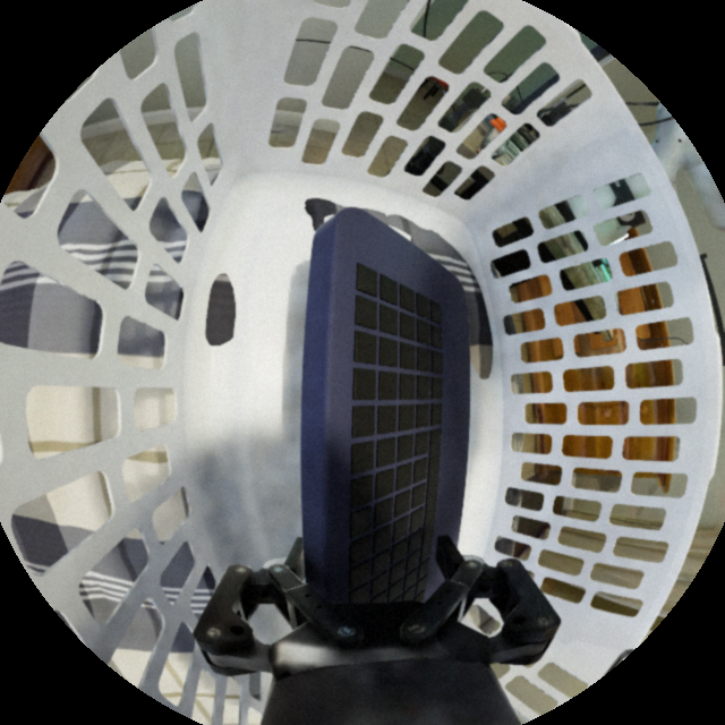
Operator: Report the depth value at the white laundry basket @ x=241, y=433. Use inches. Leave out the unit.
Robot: 7.2
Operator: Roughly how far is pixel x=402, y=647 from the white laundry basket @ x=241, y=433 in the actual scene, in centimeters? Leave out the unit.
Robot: 16.9
